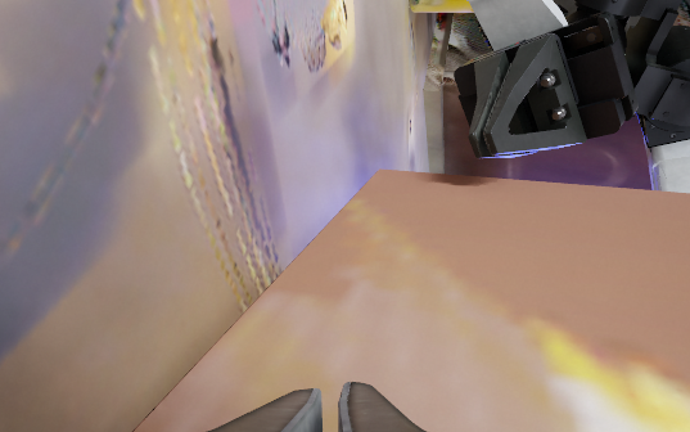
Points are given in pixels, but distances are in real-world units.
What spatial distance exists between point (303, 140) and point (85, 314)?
0.195 m

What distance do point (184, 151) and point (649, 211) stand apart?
0.735 feet

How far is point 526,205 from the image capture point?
0.869ft

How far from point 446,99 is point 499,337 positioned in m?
0.746

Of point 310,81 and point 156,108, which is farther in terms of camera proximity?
point 310,81

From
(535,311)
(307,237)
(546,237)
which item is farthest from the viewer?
(307,237)

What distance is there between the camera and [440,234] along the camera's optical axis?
225mm

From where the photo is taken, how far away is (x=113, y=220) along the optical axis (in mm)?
171

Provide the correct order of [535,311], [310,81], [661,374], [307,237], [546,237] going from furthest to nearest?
1. [307,237]
2. [310,81]
3. [546,237]
4. [535,311]
5. [661,374]

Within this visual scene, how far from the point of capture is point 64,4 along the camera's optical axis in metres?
0.144

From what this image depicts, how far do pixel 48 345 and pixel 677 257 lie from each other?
0.738 ft

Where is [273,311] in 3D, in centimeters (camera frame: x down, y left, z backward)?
(3.0, 2.3, -16.3)

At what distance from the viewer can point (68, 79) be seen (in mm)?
148

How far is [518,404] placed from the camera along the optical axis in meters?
0.122

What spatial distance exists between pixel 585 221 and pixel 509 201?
0.041m

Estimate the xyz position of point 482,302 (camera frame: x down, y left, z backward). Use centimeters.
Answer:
(2.9, -4.5, -16.8)

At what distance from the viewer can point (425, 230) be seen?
230mm

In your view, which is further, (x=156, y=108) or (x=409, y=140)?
(x=409, y=140)

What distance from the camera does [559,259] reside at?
7.90 inches

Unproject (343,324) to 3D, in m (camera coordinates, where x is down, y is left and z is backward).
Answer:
(0.033, 0.000, -0.155)

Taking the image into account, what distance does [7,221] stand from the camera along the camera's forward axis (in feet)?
0.437

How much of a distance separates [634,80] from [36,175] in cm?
37.6

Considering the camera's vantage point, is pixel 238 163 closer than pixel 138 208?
No
